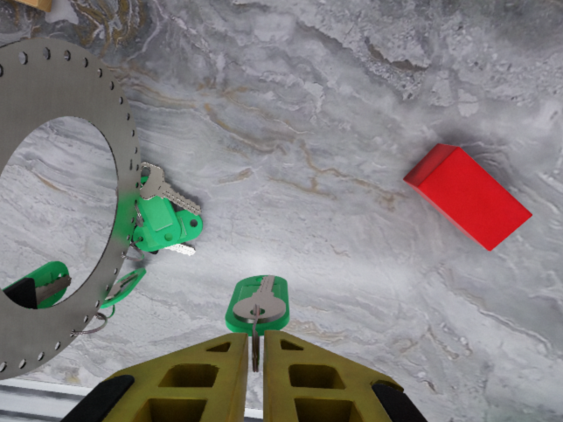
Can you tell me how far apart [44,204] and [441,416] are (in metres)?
0.348

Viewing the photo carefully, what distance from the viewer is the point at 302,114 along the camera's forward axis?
0.721 ft

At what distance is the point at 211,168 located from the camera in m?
0.230

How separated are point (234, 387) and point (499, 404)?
295mm

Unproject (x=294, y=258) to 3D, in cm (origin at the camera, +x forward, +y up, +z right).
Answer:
(24.4, -3.5, 0.8)

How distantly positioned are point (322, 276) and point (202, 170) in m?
0.113

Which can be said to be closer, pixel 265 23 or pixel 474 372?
pixel 265 23

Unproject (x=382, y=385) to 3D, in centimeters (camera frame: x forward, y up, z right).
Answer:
(6.4, -3.3, 1.9)

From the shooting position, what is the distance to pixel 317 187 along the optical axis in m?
0.231

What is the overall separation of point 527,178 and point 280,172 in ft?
0.509

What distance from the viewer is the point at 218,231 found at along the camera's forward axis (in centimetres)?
24.1

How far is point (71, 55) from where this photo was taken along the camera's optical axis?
13.2 cm

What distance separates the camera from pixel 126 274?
0.244 meters

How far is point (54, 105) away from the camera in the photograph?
0.417ft

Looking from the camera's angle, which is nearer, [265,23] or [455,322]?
[265,23]

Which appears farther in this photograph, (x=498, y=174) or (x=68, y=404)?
(x=68, y=404)

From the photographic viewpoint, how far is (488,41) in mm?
206
